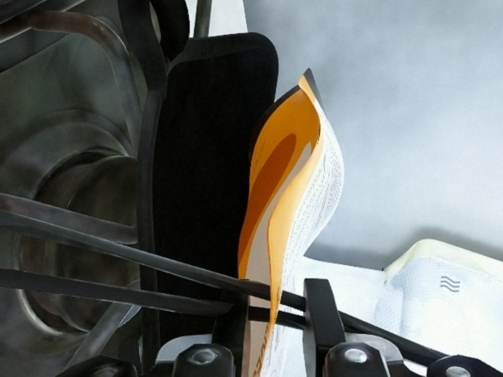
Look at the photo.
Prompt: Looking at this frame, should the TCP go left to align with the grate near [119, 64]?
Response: yes

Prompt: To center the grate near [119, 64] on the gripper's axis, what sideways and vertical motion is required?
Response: 0.056 metres to the left; 0.066 metres up

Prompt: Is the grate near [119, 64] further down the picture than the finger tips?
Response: no

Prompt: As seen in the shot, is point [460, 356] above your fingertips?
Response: no

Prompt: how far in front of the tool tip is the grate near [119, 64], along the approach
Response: 0.062 metres

